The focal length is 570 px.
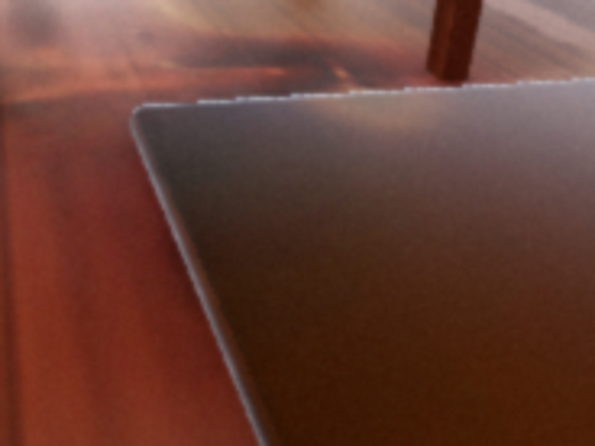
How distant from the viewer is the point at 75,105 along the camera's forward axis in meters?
0.49

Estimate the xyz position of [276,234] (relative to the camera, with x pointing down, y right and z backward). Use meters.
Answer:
(0.006, -0.005, -0.312)

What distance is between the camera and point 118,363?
0.27 meters

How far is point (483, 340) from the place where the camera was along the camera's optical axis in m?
0.24

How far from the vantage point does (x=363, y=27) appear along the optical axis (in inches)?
29.12

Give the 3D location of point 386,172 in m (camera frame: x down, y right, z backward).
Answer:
(-0.033, 0.064, -0.372)

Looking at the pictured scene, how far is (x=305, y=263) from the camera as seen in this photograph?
0.956 ft

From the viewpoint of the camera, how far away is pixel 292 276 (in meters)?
0.28

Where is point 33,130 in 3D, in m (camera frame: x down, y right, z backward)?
(-0.063, -0.169, -0.452)

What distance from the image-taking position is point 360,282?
10.99 inches

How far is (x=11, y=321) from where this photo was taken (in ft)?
0.97

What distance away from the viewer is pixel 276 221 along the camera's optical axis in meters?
0.32
